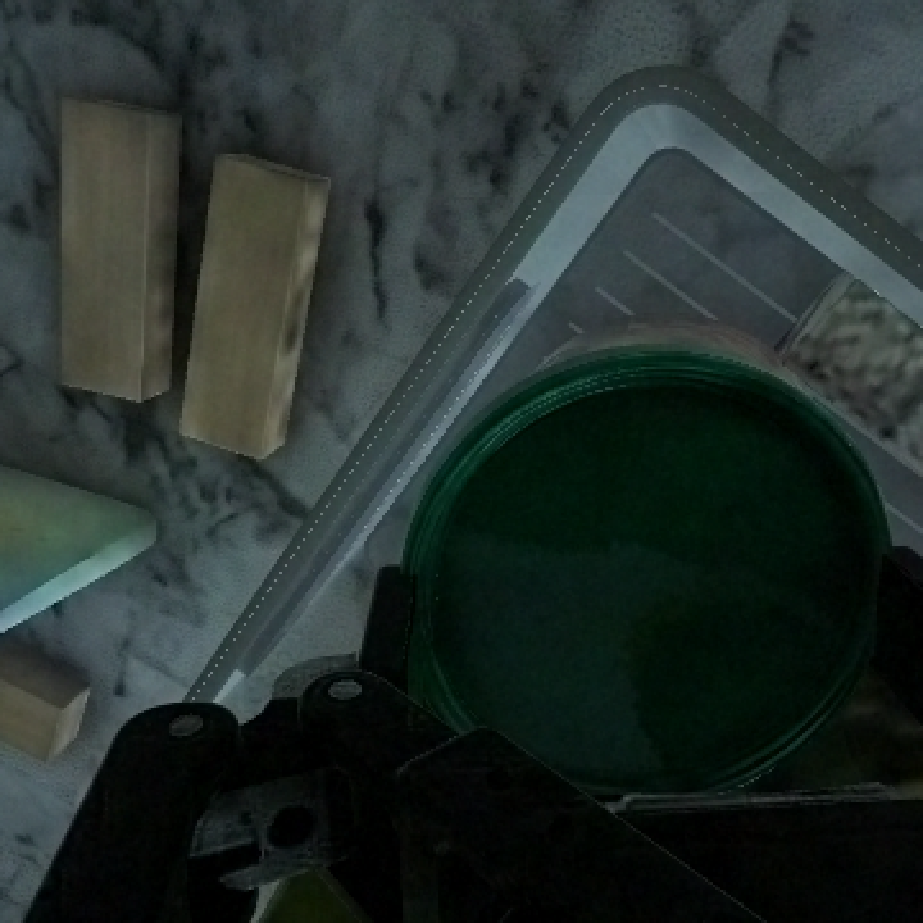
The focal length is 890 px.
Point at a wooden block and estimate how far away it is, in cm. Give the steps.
Location: (96, 214)
Edge pixels: (121, 102), (121, 397)
Size in the image = 397 - 102 = 295 px
Physical size ≈ 7.5 cm
Distance = focal length · physical size / size in the image = 890 · 7.5 / 295 = 22.6 cm
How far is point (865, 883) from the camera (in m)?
0.08
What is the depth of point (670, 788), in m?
0.16
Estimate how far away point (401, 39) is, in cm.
21.3
